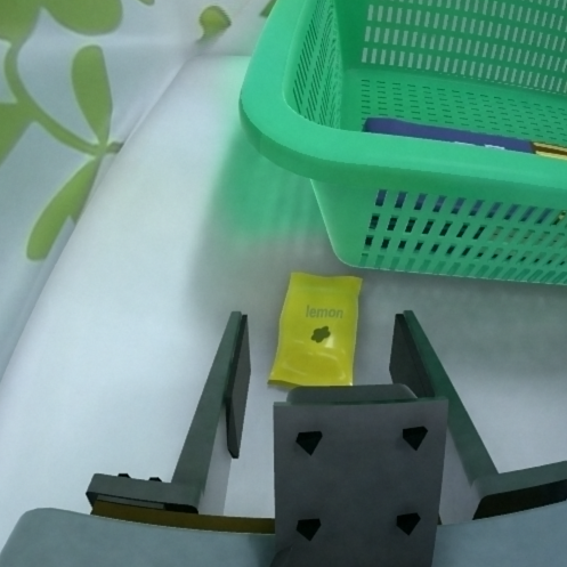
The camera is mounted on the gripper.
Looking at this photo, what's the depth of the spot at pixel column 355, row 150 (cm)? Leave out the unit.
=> 12.6
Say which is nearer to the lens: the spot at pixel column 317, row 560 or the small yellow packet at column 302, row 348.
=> spot at pixel column 317, row 560
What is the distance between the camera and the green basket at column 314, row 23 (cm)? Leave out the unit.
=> 20.9
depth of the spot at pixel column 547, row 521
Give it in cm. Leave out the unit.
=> 7.6
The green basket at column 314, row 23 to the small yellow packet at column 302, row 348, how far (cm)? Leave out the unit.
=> 16.4
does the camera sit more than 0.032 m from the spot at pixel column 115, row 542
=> Yes
